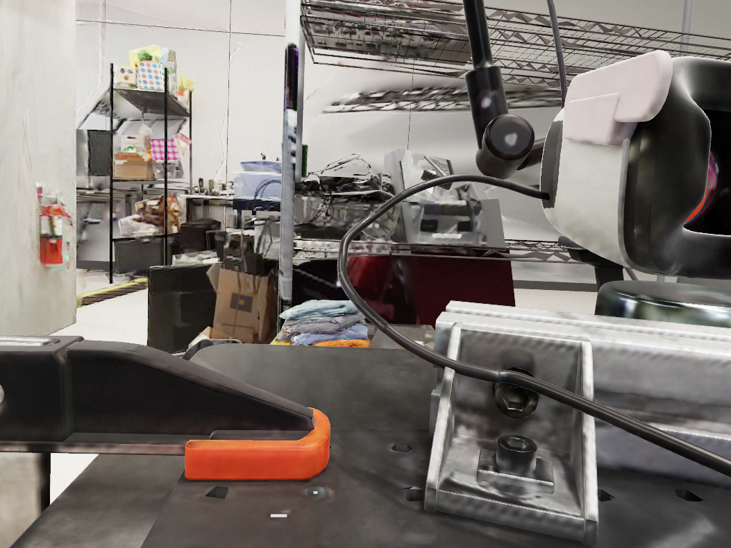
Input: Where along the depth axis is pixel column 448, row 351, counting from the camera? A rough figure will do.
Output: Around 15 cm
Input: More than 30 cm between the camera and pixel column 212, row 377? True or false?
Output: False
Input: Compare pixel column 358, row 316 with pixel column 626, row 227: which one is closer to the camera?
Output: Pixel column 626, row 227
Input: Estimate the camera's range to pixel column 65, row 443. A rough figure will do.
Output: Around 14 cm
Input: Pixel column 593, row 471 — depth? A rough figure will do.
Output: Around 12 cm
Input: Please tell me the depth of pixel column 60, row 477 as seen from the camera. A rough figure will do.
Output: Around 143 cm
